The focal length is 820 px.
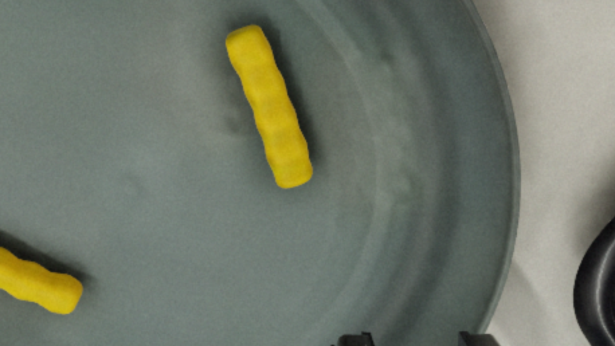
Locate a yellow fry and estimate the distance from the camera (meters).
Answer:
(273, 117), 0.260 meters

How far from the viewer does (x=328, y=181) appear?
0.928 feet

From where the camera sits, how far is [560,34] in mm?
275

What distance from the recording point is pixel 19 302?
0.295m

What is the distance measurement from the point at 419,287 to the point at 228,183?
7.8cm

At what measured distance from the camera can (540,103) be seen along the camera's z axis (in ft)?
0.929

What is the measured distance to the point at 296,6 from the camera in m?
0.260

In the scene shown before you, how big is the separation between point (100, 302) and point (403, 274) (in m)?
0.111

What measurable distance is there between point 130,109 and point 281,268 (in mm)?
78

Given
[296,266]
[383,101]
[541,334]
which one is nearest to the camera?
[383,101]

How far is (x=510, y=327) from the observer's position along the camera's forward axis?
31.6cm

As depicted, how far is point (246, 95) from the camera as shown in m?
0.259

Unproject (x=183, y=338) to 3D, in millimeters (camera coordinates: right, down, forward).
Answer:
(-46, 62, 304)

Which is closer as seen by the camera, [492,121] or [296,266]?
[492,121]

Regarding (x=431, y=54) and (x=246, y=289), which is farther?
(x=246, y=289)

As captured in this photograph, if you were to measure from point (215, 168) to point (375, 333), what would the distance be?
8.7 cm

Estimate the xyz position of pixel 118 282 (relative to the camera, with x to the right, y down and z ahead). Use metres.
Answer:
(-0.068, 0.039, 0.294)

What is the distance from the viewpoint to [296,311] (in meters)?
0.302
